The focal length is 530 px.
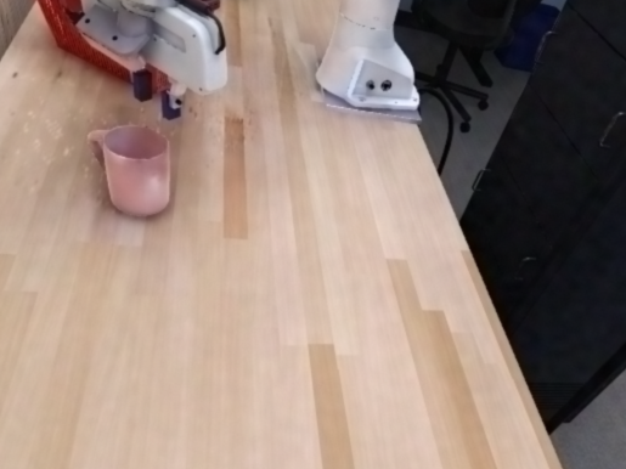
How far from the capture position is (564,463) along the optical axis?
1.435 metres

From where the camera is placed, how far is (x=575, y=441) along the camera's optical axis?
149.9 cm

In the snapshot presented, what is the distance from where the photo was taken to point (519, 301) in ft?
3.535

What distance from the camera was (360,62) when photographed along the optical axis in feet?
3.526

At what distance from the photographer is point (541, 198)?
1037 mm

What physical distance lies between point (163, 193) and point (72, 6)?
422 millimetres

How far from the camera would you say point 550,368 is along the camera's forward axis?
124.8cm

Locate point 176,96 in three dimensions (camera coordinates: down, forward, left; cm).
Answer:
(-16.1, 68.8, 15.9)

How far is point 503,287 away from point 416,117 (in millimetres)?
419

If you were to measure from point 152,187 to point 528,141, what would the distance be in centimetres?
77.6

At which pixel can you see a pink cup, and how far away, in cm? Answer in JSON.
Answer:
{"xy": [130, 170], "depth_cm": 71.9}

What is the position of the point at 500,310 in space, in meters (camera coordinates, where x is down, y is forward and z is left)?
(0.176, 1.144, -0.428)

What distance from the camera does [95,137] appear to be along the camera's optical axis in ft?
2.483

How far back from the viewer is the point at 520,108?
115.5 centimetres
